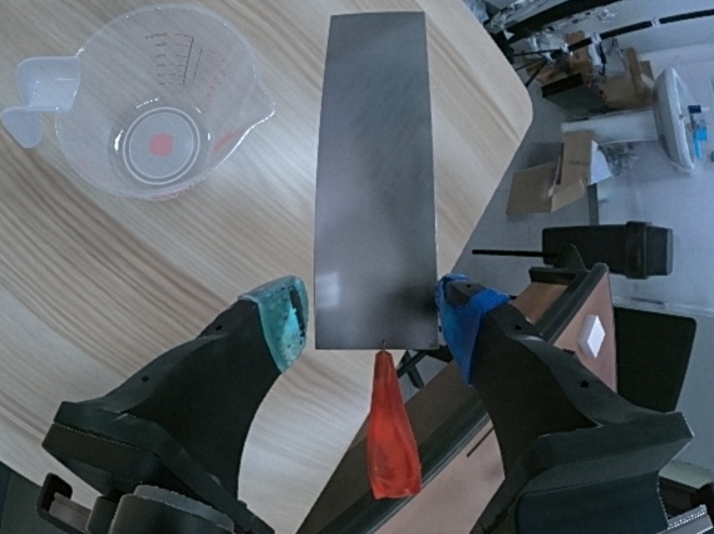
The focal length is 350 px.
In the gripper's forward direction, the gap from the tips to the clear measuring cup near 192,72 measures 10 cm.
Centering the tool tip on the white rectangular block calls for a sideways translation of 28 cm to the right.
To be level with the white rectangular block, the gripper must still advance 22 cm.
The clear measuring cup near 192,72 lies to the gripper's left.
